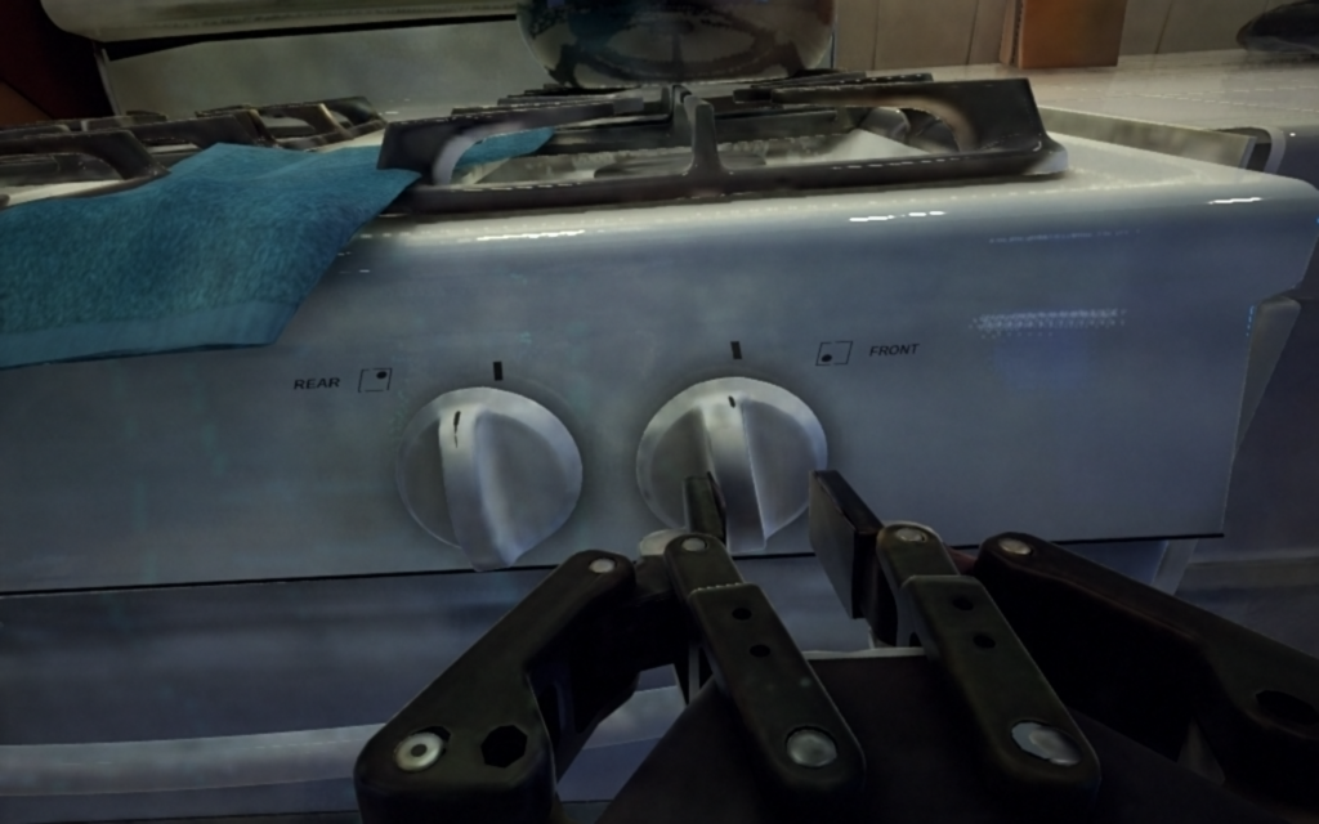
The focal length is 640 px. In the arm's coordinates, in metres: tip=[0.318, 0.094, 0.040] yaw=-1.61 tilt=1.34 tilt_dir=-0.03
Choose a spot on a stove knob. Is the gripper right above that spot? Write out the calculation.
Stove knob: at (500, 460)
Spot straight below the gripper: (753, 701)
Error right in the image: about -0.073 m
Error up in the image: about 0.022 m
Image right, in the arm's axes = (cos(yaw), sin(yaw)) = (cos(-1.61), sin(-1.61)) = (-0.039, -0.999)
Image up, in the arm's axes = (-sin(yaw), cos(yaw)) = (0.999, -0.039)
Move = error right * image right + error up * image up = -0.073 * (-0.039, -0.999) + 0.022 * (0.999, -0.039) = (0.025, 0.072) m
New position = tip + move = (0.318, 0.094) + (0.025, 0.072) = (0.343, 0.166) m
Length of the move = sqrt(0.025^2 + 0.072^2) = 0.076 m
Lined up (within 0.02 m)? 0.076 >= 0.02, so no
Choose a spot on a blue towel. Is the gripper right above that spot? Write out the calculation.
Blue towel: at (224, 251)
Spot straight below the gripper: (753, 701)
Error right in the image: about -0.134 m
Error up in the image: about 0.030 m
Image right, in the arm's axes = (cos(yaw), sin(yaw)) = (cos(-1.61), sin(-1.61)) = (-0.039, -0.999)
Image up, in the arm's axes = (-sin(yaw), cos(yaw)) = (0.999, -0.039)
Move = error right * image right + error up * image up = -0.134 * (-0.039, -0.999) + 0.030 * (0.999, -0.039) = (0.035, 0.133) m
New position = tip + move = (0.318, 0.094) + (0.035, 0.133) = (0.353, 0.227) m
Length of the move = sqrt(0.035^2 + 0.133^2) = 0.138 m
Lined up (within 0.02 m)? 0.138 >= 0.02, so no
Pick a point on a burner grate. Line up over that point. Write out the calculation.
Burner grate: at (943, 128)
Spot straight below the gripper: (753, 701)
Error right in the image: about 0.118 m
Error up in the image: about 0.189 m
Image right, in the arm's axes = (cos(yaw), sin(yaw)) = (cos(-1.61), sin(-1.61)) = (-0.039, -0.999)
Image up, in the arm's axes = (-sin(yaw), cos(yaw)) = (0.999, -0.039)
Move = error right * image right + error up * image up = 0.118 * (-0.039, -0.999) + 0.189 * (0.999, -0.039) = (0.184, -0.125) m
New position = tip + move = (0.318, 0.094) + (0.184, -0.125) = (0.502, -0.031) m
Length of the move = sqrt(0.184^2 + (-0.125)^2) = 0.222 m
Already lined up (within 0.02 m)? 0.222 >= 0.02, so no
